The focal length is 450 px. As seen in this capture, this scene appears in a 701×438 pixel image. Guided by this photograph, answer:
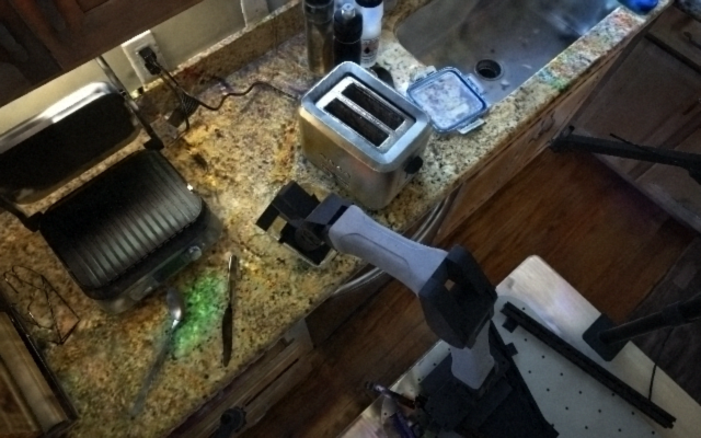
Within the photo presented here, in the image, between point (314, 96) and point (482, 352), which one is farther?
point (314, 96)

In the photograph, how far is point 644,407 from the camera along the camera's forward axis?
36.64 inches

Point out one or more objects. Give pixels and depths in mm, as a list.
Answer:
- black electric grill [42,142]: 800 mm
- dinner knife [228,321]: 926 mm
- wooden kitchen utensil [56,421]: 793 mm
- silver bread toaster [347,137]: 892 mm

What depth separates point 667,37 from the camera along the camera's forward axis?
1.549m

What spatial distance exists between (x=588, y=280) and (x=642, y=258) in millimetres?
286

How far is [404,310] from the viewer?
73.65 inches

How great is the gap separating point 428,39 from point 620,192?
1.285 m

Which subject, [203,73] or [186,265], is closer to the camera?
[186,265]

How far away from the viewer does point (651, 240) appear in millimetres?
2036

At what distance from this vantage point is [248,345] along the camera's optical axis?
91.1cm

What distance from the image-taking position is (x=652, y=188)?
6.459 ft

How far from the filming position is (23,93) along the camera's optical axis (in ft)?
1.895

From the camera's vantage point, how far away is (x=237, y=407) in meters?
0.659

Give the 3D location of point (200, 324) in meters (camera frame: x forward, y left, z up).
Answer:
(0.926, 0.311, -0.220)

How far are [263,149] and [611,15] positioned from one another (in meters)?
1.116

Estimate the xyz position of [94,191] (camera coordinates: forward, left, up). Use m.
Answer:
(0.952, 0.546, 0.060)

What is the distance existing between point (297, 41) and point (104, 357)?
3.051ft

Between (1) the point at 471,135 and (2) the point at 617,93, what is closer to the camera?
(1) the point at 471,135
